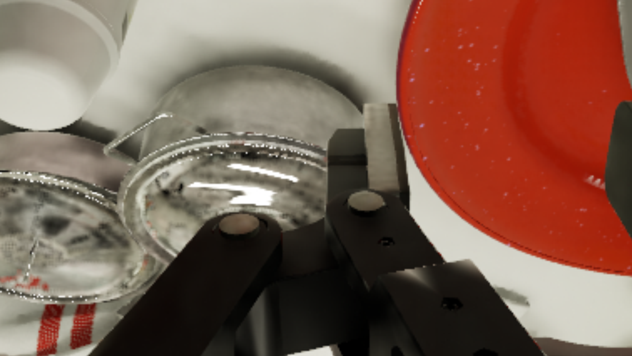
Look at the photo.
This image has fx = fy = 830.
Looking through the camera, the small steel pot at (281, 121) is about 27.6 cm away.
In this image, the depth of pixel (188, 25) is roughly 28.2 cm.
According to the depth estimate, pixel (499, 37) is 26.3 cm from the camera.
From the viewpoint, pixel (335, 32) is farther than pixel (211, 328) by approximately 18.2 cm.
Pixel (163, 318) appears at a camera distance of 10.2 cm.
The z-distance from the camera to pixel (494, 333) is 9.0 cm.
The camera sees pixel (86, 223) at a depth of 32.4 cm.
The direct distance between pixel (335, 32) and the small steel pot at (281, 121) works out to 3.6 cm.
